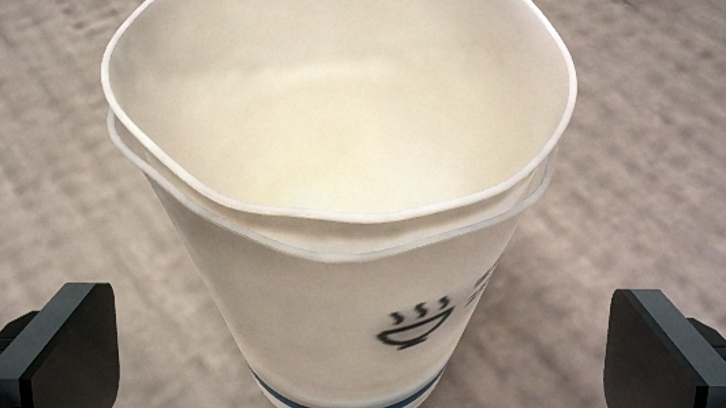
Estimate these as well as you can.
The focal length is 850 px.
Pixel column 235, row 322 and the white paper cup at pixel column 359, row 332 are 2.9 cm apart.
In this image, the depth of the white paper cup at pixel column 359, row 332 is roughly 15.0 cm.
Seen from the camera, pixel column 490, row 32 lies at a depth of 16.4 cm.
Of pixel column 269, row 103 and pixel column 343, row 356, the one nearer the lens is pixel column 343, row 356.
